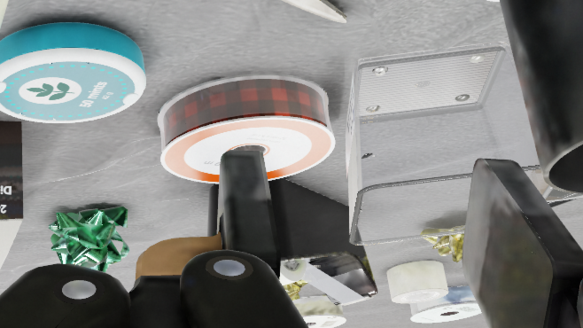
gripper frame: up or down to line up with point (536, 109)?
down
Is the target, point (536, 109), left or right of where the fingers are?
right
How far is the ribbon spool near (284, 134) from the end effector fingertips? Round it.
roughly 38 cm
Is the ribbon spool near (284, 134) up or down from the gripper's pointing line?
down
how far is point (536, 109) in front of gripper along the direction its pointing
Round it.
roughly 17 cm
